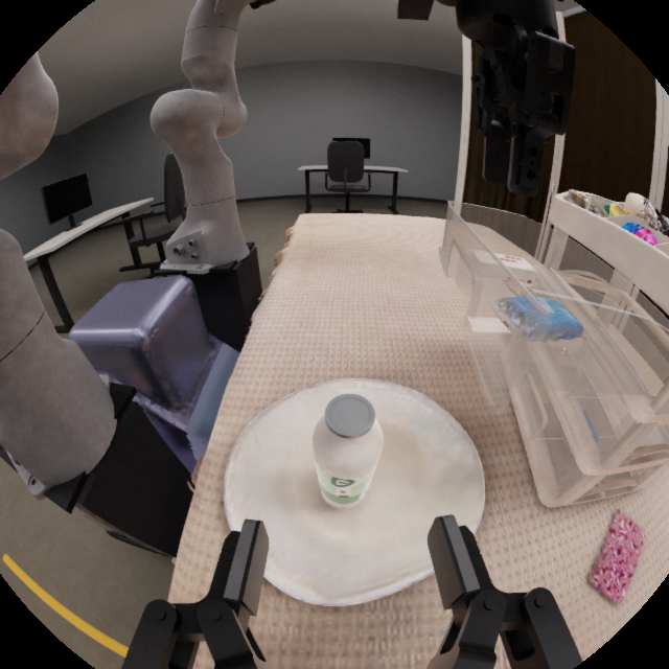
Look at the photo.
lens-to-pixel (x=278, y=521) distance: 17 cm.
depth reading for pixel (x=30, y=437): 13 cm.
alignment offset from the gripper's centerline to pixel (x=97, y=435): Left by 24 cm, down by 5 cm.
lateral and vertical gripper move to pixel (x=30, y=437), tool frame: Left by 28 cm, down by 2 cm.
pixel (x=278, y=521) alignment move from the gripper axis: Left by 5 cm, down by 8 cm.
